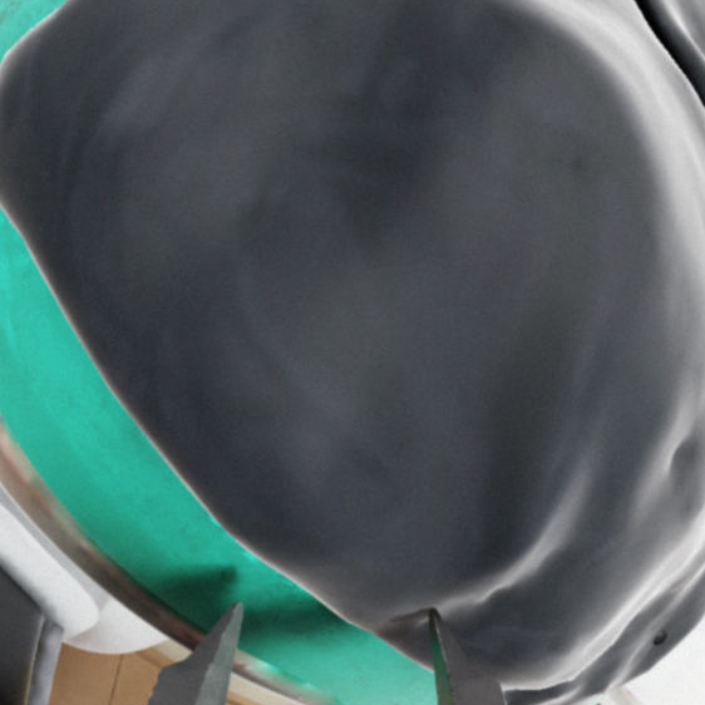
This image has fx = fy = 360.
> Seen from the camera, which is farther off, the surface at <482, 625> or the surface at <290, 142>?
surface at <482, 625>
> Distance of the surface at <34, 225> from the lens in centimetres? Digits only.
5.9
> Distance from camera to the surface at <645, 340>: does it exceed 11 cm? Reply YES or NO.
NO.
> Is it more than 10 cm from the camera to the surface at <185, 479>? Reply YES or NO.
NO.
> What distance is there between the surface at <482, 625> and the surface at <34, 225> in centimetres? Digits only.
18.4
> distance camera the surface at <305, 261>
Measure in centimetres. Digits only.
6.6
